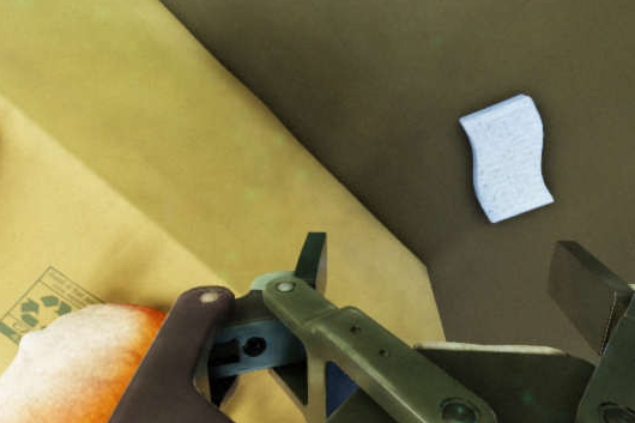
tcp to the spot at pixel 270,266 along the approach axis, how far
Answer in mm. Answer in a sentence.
The fingertips would draw even with the spot at pixel 270,266 after a forward move of 47 mm.
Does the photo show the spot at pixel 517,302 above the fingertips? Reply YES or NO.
NO.
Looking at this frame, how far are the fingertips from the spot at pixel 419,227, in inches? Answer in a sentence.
The distance from the fingertips to the spot at pixel 419,227 is 11.6 in.
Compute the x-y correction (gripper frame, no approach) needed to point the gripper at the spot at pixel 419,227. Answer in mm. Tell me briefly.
Shift 35 mm right and 108 mm down.
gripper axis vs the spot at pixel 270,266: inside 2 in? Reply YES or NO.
NO.
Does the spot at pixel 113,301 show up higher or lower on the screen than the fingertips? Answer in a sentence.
In the photo, the spot at pixel 113,301 appears lower than the fingertips.
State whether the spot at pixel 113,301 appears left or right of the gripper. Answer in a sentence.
In this image, the spot at pixel 113,301 sits on the gripper's left.
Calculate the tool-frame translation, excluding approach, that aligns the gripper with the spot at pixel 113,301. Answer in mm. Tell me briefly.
Move the gripper 141 mm left and 35 mm down.
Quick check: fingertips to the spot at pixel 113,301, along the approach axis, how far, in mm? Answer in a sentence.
The forward offset of the spot at pixel 113,301 from the gripper's fingertips along the tool axis is 10 mm.
